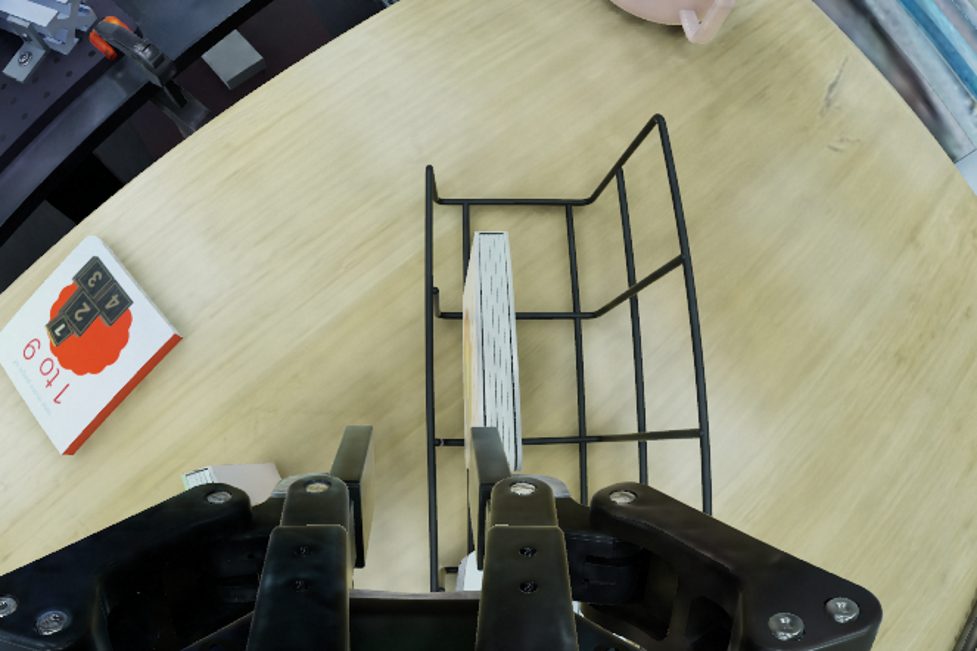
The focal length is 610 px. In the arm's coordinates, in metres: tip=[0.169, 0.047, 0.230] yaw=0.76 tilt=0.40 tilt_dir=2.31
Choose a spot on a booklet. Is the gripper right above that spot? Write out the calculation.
Booklet: pixel (489, 299)
Spot straight below the gripper: (425, 457)
Error right in the image ≈ 0.024 m
Error up in the image ≈ 0.057 m
Image right, in the arm's axes = (cos(yaw), sin(yaw)) = (cos(0.76), sin(0.76)) = (0.725, 0.689)
Image up, in the arm's axes = (-sin(yaw), cos(yaw)) = (-0.689, 0.725)
Move = error right * image right + error up * image up = 0.024 * (0.725, 0.689) + 0.057 * (-0.689, 0.725) = (-0.022, 0.058) m
Goal = tip + move = (0.169, 0.047) + (-0.022, 0.058) = (0.147, 0.105) m
Distance to move = sqrt((-0.022)^2 + 0.058^2) = 0.062 m
Lined up (within 0.02 m)? 0.062 >= 0.02, so no
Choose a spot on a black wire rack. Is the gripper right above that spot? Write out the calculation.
Black wire rack: pixel (699, 367)
Spot straight below the gripper: (425, 457)
Error right in the image ≈ 0.101 m
Error up in the image ≈ 0.029 m
Image right, in the arm's axes = (cos(yaw), sin(yaw)) = (cos(0.76), sin(0.76)) = (0.725, 0.689)
Image up, in the arm's axes = (-sin(yaw), cos(yaw)) = (-0.689, 0.725)
Move = error right * image right + error up * image up = 0.101 * (0.725, 0.689) + 0.029 * (-0.689, 0.725) = (0.053, 0.091) m
Goal = tip + move = (0.169, 0.047) + (0.053, 0.091) = (0.222, 0.138) m
Distance to move = sqrt(0.053^2 + 0.091^2) = 0.105 m
Lined up (within 0.02 m)? 0.105 >= 0.02, so no
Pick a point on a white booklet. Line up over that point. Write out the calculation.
White booklet: pixel (117, 333)
Spot straight below the gripper: (425, 457)
Error right in the image ≈ -0.172 m
Error up in the image ≈ 0.060 m
Image right, in the arm's axes = (cos(yaw), sin(yaw)) = (cos(0.76), sin(0.76)) = (0.725, 0.689)
Image up, in the arm's axes = (-sin(yaw), cos(yaw)) = (-0.689, 0.725)
Move = error right * image right + error up * image up = -0.172 * (0.725, 0.689) + 0.060 * (-0.689, 0.725) = (-0.166, -0.075) m
Goal = tip + move = (0.169, 0.047) + (-0.166, -0.075) = (0.003, -0.028) m
Distance to move = sqrt((-0.166)^2 + (-0.075)^2) = 0.182 m
Lined up before moving (within 0.02 m)? 0.182 >= 0.02, so no
